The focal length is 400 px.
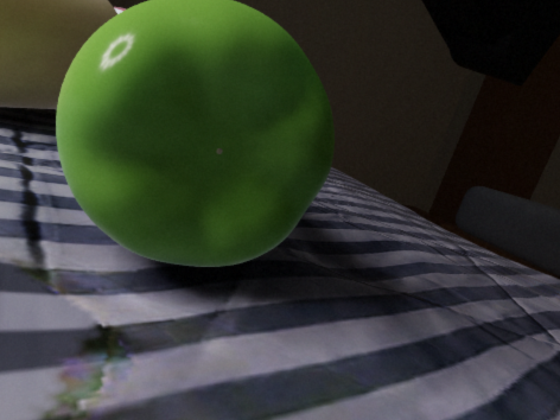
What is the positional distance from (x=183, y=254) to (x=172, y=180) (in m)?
0.018

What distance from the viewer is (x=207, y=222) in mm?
89

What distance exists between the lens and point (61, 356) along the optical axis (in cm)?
6.7

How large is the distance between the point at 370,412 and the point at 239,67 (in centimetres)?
7.0

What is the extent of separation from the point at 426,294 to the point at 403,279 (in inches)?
0.50

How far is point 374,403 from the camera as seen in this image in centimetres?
7.6

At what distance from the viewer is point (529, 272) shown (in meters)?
0.243

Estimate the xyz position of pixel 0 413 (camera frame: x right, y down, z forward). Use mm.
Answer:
(-36, 27, 54)

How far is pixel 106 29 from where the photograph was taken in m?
0.079

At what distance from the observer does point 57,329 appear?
7.3 cm

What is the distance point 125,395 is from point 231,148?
5.1cm

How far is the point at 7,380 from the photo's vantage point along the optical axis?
6.0 cm

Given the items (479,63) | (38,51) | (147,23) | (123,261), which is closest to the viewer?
(147,23)

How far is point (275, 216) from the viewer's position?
92 mm

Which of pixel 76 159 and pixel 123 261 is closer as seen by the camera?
pixel 76 159

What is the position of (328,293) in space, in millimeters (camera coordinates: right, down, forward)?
(14, 24, 115)

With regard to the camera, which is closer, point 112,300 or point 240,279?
point 112,300

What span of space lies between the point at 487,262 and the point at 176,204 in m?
0.201

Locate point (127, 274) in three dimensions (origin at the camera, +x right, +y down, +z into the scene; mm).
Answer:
(-37, 16, 98)

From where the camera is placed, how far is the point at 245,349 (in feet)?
0.264

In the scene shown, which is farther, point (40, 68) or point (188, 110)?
point (40, 68)

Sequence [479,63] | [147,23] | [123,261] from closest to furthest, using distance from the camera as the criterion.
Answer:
[147,23]
[123,261]
[479,63]

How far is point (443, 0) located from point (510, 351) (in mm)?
422
